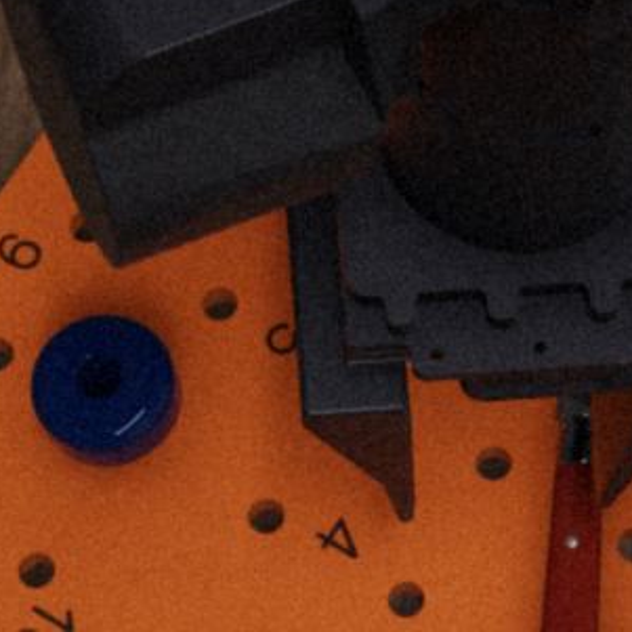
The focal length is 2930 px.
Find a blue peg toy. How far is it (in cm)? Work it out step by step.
Position in the image: (135, 397)
Opposite edges: (72, 323), (140, 459)
Size in pixels = √((140 - 72)² + (459 - 323)²) = 152 px
Real size ≈ 3.5 cm
Depth = focal length × real size / size in pixels = 2930 × 3.5 / 152 = 67.5 cm
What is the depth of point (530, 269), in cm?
57.0
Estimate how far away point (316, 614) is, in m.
0.694
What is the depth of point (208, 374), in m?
0.717
